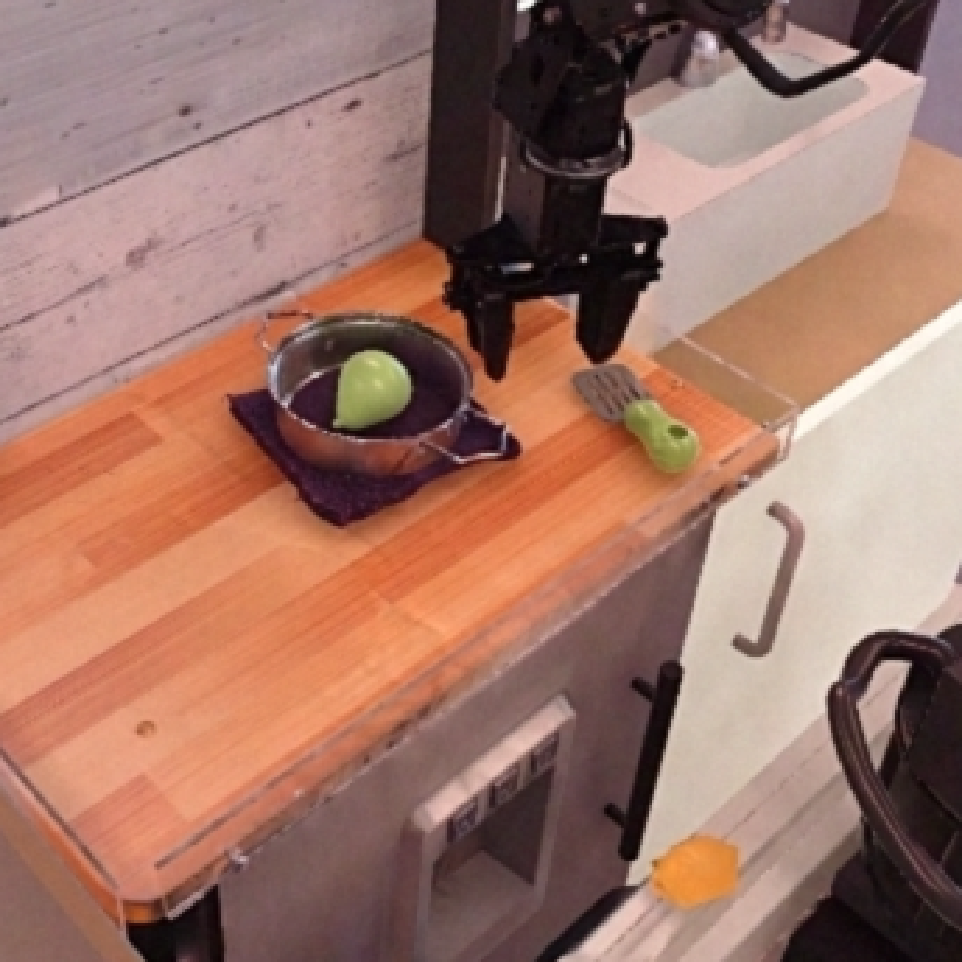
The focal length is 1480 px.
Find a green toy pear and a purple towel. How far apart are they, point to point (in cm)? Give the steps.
Green toy pear: at (364, 381), depth ≈ 69.2 cm
Purple towel: at (345, 493), depth ≈ 67.1 cm
Gap across the image ≈ 5.2 cm
Depth gap = 69.2 − 67.1 = 2.1 cm
Straight-line distance = √(gap across the image² + depth gap²) = √(5.2² + 2.1²) = 5.6 cm
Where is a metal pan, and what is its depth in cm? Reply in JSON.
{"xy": [331, 350], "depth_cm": 73.8}
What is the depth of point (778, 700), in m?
1.075
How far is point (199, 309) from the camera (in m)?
0.759
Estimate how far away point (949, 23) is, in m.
2.236
